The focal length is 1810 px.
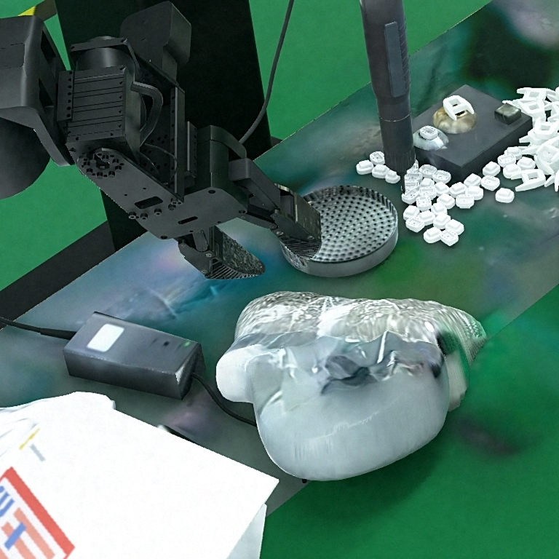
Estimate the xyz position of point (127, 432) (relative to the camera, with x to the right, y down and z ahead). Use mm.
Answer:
(-117, 118, 1391)

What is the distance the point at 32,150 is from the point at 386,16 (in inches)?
15.51

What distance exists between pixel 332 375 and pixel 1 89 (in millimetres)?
387

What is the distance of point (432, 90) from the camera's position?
1849 millimetres

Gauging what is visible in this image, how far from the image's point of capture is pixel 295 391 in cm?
142.1

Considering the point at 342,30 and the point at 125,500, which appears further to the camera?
the point at 342,30

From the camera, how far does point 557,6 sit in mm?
1937

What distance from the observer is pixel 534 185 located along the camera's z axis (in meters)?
1.70

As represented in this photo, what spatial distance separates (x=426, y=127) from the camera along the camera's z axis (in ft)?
5.73

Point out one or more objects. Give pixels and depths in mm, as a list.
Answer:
- white bracket [552, 125]: 1732 mm
- dark grey power adapter [161, 364]: 1541 mm

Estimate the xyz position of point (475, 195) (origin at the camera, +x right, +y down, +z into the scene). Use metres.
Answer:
(0.184, -0.079, 1.702)

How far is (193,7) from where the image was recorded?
195.8cm

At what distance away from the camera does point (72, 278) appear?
2.37m

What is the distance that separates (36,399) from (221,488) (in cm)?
30.1

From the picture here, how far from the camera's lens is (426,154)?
174.4 centimetres

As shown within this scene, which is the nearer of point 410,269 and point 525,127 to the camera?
point 410,269

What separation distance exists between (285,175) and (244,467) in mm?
493

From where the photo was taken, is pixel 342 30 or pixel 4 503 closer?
pixel 4 503
